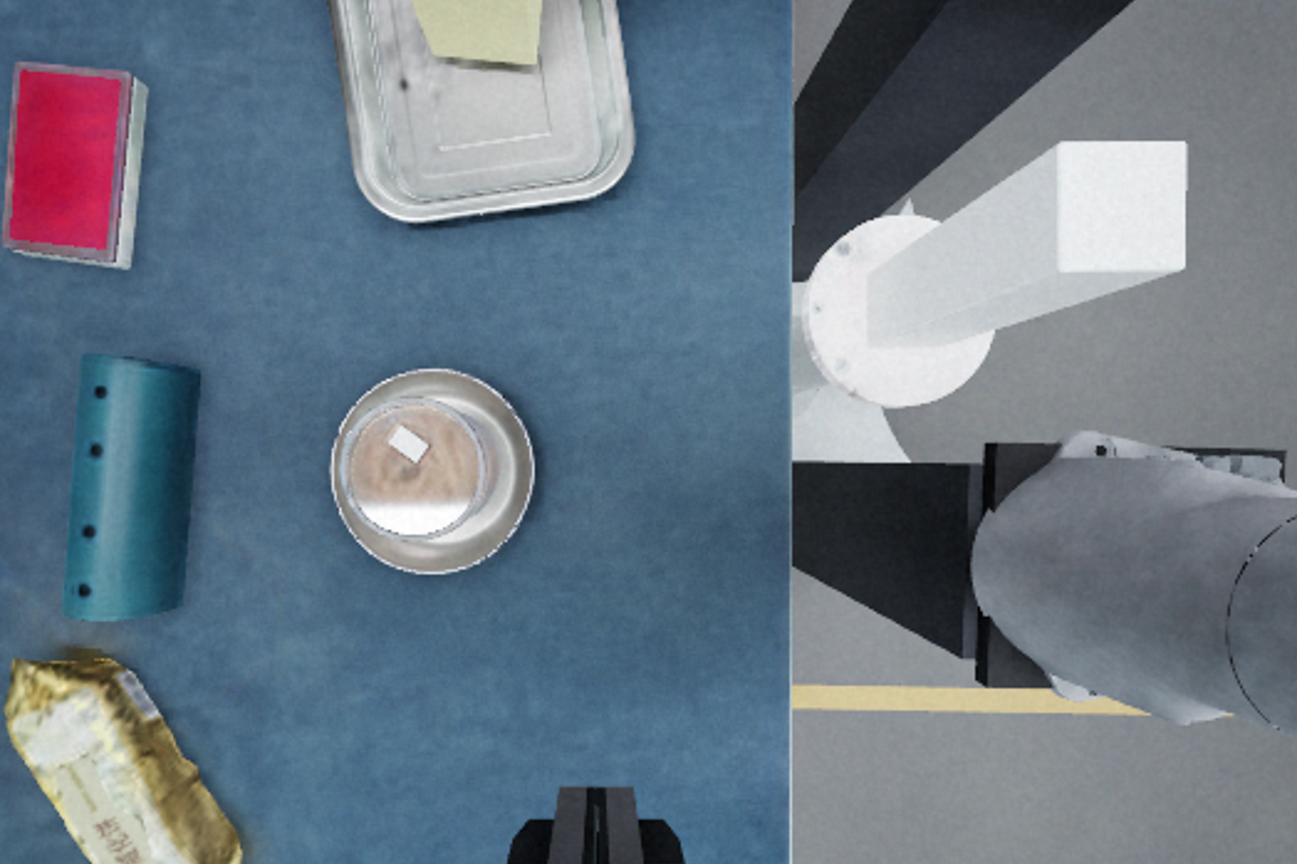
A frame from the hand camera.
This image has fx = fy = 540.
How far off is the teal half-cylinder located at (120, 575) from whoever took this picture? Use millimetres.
About 339 millimetres.

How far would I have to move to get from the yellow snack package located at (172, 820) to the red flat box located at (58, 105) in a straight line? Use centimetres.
About 47.0 centimetres apart.

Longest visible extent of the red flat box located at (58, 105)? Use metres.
That's around 0.126 metres.

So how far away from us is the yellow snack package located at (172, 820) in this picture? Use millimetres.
The depth is 345 millimetres.

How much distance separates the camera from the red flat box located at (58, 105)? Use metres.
Roughly 0.355 metres from the viewpoint.

